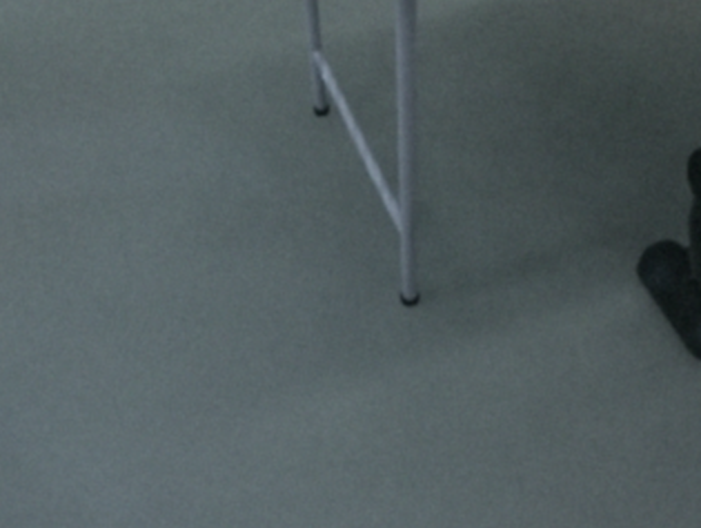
Verify: the spot at pixel 492,428 has smaller depth from the camera than the spot at pixel 123,130. yep
Let me know the depth of the spot at pixel 564,399. Roughly is fine. 4ft
Let me know the depth of the spot at pixel 225,290. Roughly is fine. 5ft
Guess how far the spot at pixel 515,319 is from the lens. Roughly is fine. 4ft
Estimate the camera's range to the spot at pixel 388,110. Roughly is fine. 6ft
What distance is the spot at pixel 85,170 from the camera at? Roughly is fine. 5ft
Compute the norm of the vector from the spot at pixel 85,170 to the spot at pixel 564,399. Roughly is fine. 3ft
